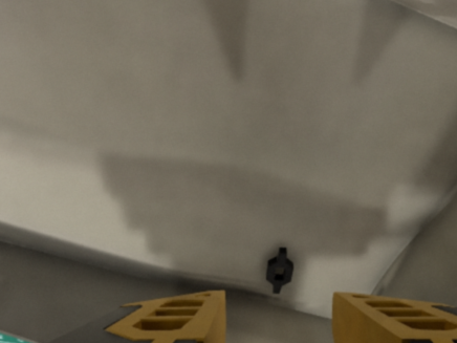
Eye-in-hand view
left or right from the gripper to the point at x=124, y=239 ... Left
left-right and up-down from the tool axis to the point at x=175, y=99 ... Left by 35 mm, up by 71 mm
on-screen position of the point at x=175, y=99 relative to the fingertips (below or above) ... Above
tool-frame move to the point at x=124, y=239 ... Left by 63 mm, up by 13 mm, forward by 34 mm
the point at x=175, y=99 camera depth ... 126 mm
